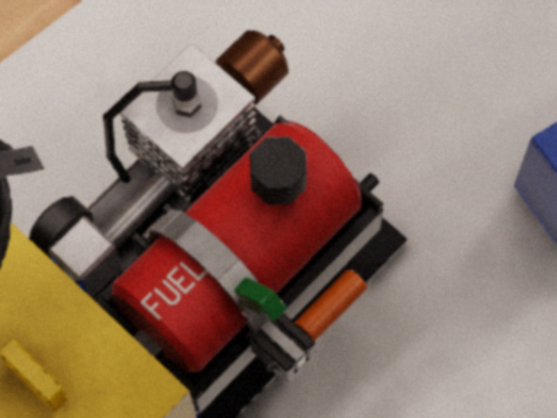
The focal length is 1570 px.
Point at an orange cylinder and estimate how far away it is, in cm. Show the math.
Position in the image: (351, 291)
Edge pixels: (304, 332), (359, 277)
Size in the image = sqrt((359 - 304)**2 + (332 - 277)**2) = 78 px
Physical size ~ 4.2 cm
Distance = focal length * physical size / size in the image = 1570 * 4.2 / 78 = 84.5 cm
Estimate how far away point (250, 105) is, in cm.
83.8
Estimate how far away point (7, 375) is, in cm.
78.1
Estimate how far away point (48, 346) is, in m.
0.785
